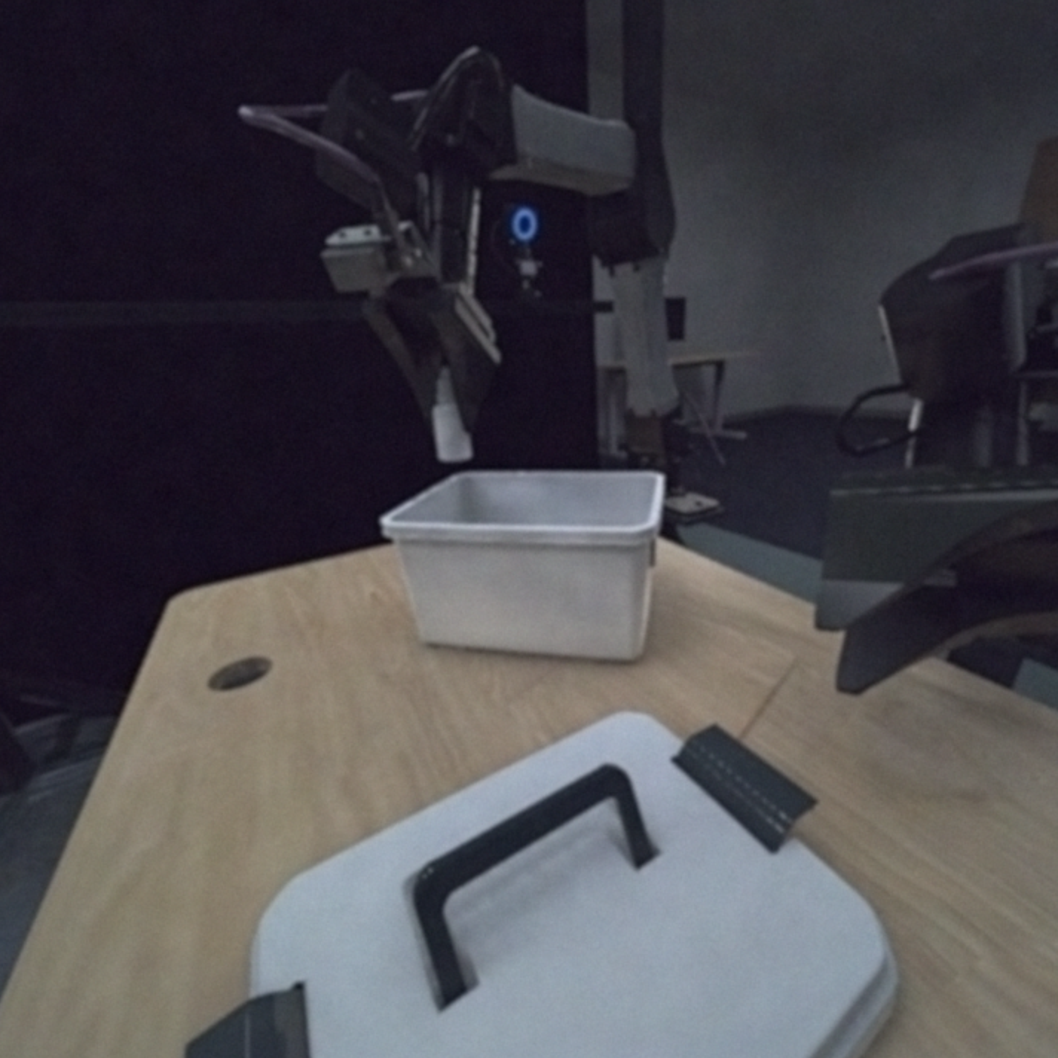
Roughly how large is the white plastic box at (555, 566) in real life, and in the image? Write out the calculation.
Real size ≈ 21.8 cm
Edge pixels: (401, 566), (653, 566)
Size in pixels = 653 - 401 = 252 px
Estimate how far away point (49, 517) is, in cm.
117.2
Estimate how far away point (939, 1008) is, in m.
0.192
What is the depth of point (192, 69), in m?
1.116
